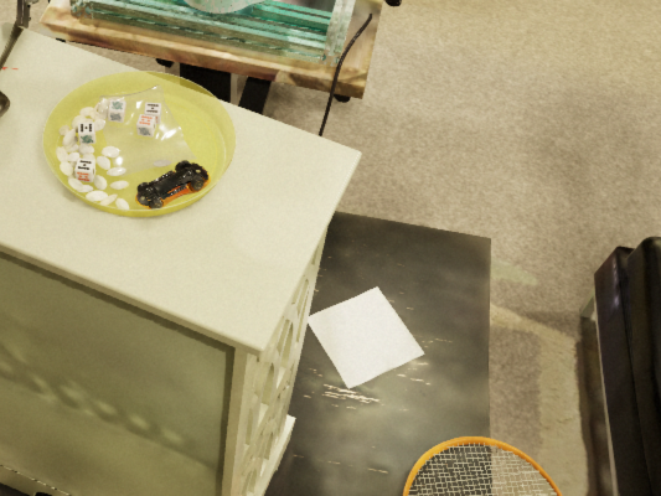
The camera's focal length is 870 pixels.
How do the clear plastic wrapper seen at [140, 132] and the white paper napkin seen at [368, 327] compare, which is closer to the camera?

The clear plastic wrapper

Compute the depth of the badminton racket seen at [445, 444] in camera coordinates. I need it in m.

Roughly 1.52m

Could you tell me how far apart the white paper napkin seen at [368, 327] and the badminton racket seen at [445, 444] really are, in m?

Roughly 0.26m

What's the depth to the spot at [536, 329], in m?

Roughly 2.17m

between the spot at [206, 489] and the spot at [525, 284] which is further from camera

The spot at [525, 284]

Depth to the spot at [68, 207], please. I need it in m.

Roughly 0.81m

